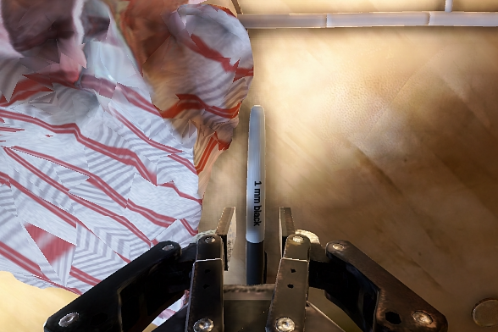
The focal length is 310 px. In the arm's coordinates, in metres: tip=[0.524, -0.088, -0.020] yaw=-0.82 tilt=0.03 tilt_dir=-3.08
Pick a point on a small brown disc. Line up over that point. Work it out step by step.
Small brown disc: at (485, 308)
Where the gripper would land: (258, 213)
Gap right in the image ≈ 0.160 m
Gap up in the image ≈ -0.072 m
Image right, in the arm's axes = (cos(yaw), sin(yaw)) = (cos(-0.82), sin(-0.82)) = (0.682, -0.731)
Image up, in the arm's axes = (-sin(yaw), cos(yaw)) = (0.731, 0.682)
Move = gap right × image right + gap up × image up = 0.160 × (0.682, -0.731) + (-0.072) × (0.731, 0.682) = (0.056, -0.166) m
New position = tip + move = (0.524, -0.088) + (0.056, -0.166) = (0.580, -0.254) m
Distance to move = √(0.056² + (-0.166)²) = 0.175 m
Lined up before moving (within 0.02 m)? 0.175 ≥ 0.02, so no
